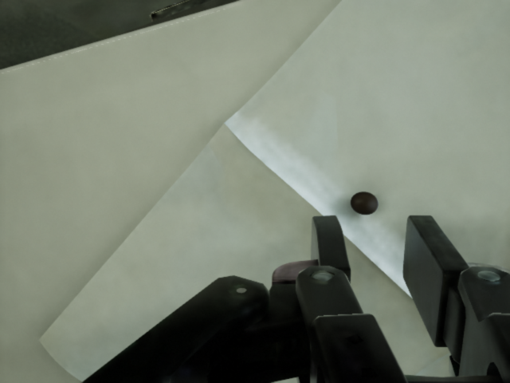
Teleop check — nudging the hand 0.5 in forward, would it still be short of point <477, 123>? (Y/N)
Y
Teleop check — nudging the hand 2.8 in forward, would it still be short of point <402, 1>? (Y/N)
N
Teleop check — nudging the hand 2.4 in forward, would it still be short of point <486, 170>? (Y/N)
N
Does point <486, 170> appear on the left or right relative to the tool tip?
The answer is right.
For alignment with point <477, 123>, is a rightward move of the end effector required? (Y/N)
Y
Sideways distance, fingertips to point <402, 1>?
Probably 1.0 cm right.
